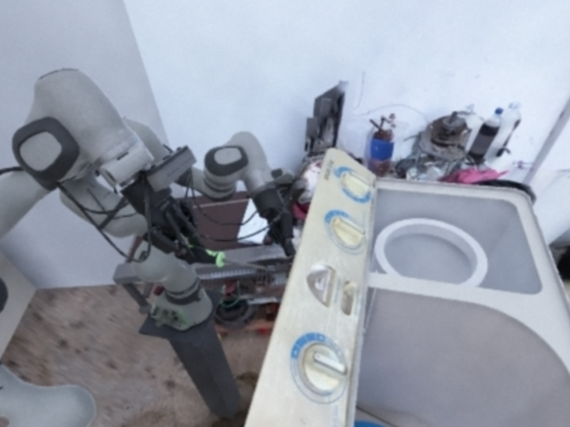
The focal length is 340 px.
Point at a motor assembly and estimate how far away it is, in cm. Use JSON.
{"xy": [436, 138], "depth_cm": 157.8}
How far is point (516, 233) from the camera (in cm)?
64.2
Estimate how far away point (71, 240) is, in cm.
223.9
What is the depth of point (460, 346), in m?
0.600
